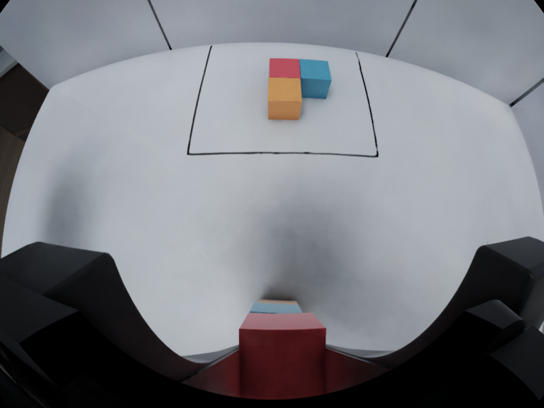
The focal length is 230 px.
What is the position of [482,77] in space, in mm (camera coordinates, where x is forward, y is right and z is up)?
(286, 450, 269)

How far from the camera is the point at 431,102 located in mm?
301

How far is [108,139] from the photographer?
11.19 inches

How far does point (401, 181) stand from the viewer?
0.264m

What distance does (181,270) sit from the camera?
9.39 inches

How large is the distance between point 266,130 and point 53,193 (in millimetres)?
372

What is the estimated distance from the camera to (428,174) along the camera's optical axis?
0.876 feet

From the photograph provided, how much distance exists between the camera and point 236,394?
7.6 cm

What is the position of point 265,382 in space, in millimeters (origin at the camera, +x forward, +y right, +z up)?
(84, -3, -83)

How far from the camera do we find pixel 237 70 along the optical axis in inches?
12.22

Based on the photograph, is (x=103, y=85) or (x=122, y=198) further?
(x=103, y=85)

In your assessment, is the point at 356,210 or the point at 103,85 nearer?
the point at 356,210

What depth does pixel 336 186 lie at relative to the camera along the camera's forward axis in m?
0.262

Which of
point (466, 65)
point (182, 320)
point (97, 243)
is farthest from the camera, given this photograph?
point (466, 65)

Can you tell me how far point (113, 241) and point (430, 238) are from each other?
1.350 feet

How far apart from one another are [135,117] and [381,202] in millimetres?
370

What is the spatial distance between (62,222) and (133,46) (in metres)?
0.337
